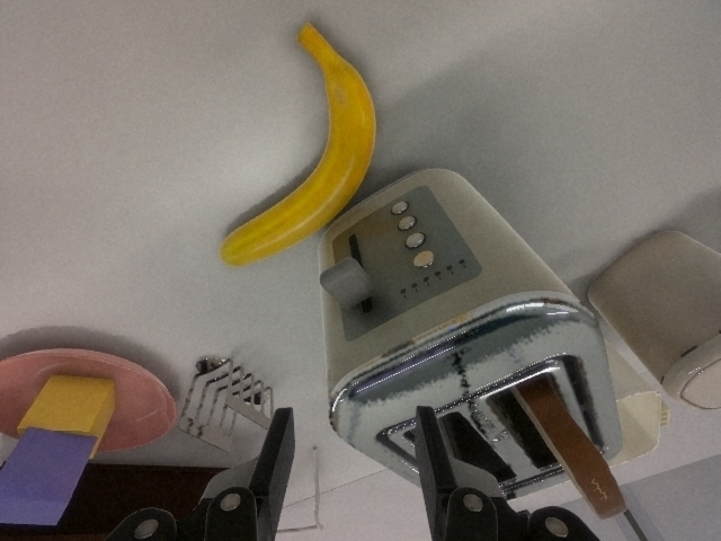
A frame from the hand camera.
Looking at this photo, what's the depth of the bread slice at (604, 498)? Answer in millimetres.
around 187 millimetres

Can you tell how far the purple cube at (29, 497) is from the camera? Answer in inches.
around 11.8 inches

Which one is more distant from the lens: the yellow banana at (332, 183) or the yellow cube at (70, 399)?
the yellow cube

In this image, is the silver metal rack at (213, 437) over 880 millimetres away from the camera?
nope

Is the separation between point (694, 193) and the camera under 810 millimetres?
yep

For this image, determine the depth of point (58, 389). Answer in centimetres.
around 36.9 centimetres

